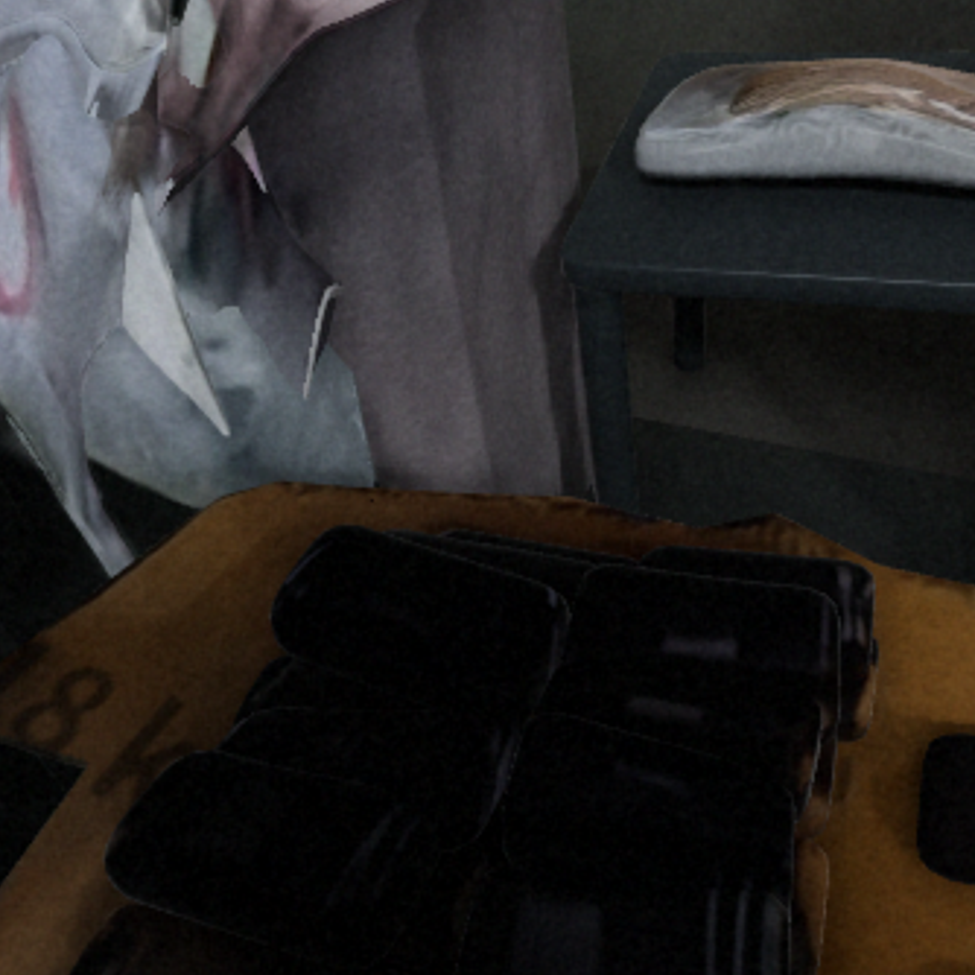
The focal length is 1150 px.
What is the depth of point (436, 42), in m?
0.564
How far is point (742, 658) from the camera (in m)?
0.299
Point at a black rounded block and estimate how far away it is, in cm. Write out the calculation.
Position in the image: (325, 848)
Edges: (244, 936), (299, 770)
Span in pixels = √((299 - 244)² + (936 - 770)²) = 175 px
Actual span ≈ 4.0 cm
Distance = focal length × actual span / span in pixels = 1150 × 4.0 / 175 = 26.3 cm
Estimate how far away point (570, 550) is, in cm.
37.7
